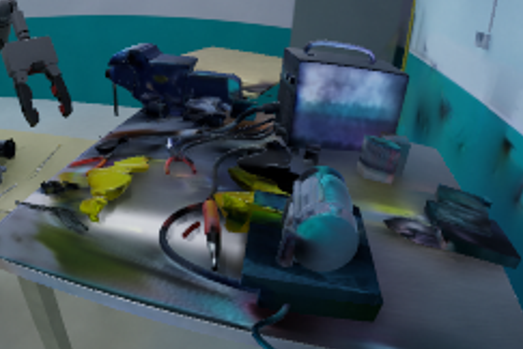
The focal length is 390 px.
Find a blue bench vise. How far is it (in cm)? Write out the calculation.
Position in the image: (166, 74)
Endpoints: (174, 56), (174, 116)
Size in pixels = 116 - 56 = 60 px
Physical size ≈ 24.5 cm
Distance = focal length × physical size / size in pixels = 390 × 24.5 / 60 = 159.2 cm
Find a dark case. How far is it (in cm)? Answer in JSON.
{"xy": [472, 235], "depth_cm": 90.2}
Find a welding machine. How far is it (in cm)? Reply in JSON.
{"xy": [321, 102], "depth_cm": 120.9}
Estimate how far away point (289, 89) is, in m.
1.25
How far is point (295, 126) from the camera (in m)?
1.25
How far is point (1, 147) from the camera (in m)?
1.23
